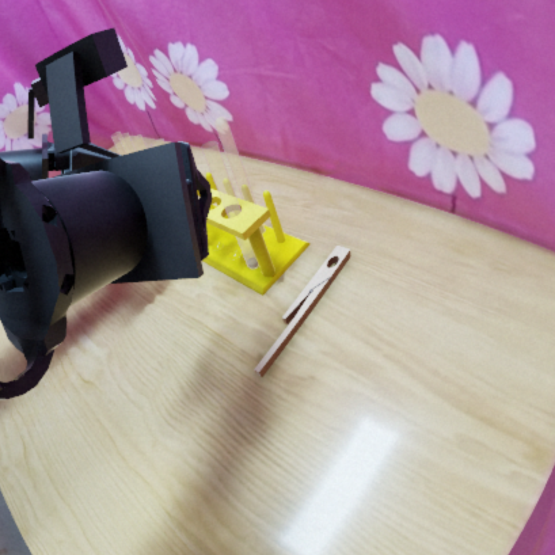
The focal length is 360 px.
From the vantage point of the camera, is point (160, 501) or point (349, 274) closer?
point (160, 501)

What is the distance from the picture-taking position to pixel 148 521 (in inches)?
9.89

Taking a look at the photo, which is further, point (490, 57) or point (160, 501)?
point (160, 501)

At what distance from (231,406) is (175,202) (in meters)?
0.216

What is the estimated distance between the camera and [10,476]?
0.966ft

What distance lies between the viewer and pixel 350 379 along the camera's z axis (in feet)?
0.996

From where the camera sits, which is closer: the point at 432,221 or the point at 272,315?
the point at 272,315

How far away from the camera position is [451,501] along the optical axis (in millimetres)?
213

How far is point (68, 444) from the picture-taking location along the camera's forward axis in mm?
315

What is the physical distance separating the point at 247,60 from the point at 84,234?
0.397 meters

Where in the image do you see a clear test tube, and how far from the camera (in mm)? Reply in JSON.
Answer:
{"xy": [220, 171], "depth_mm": 314}

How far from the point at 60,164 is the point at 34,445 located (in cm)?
31.3

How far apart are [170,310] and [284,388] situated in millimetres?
173

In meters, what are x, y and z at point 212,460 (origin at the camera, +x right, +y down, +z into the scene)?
(-0.056, 0.159, 0.281)

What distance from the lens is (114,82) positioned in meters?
0.664

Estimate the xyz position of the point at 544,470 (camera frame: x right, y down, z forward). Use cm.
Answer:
(21.1, 15.5, 20.1)

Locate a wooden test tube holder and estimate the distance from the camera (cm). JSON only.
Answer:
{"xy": [324, 272], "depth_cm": 37.4}

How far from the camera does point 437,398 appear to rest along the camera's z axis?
271mm

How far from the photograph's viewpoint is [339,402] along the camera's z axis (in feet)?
0.959
